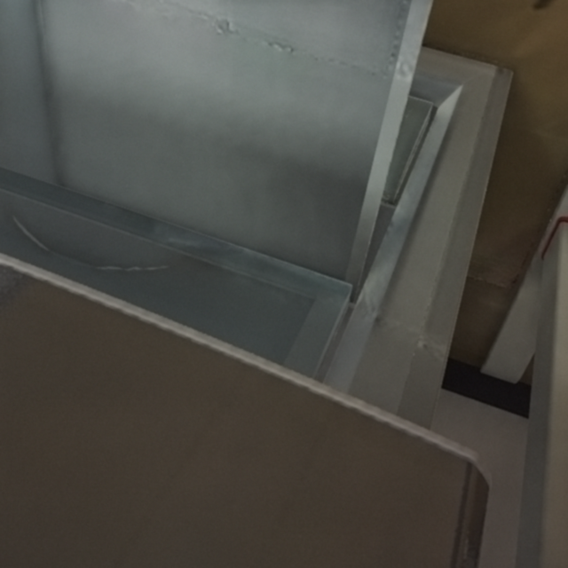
Question: Let me know the depth of point (354, 359). Tell me briefly.
Answer: Maybe 384 millimeters.

Question: Which is further off, point (324, 109) or point (474, 100)? Answer in a sentence.
Answer: Point (474, 100) is deeper.

Question: Depth-wise, which is further back, point (345, 412) or point (76, 472)? Answer in a sentence.
Answer: Point (345, 412) is more distant.

Question: What's the distance to point (60, 332) from the camera position? Tell me briefly.
Answer: Roughly 259 millimeters.

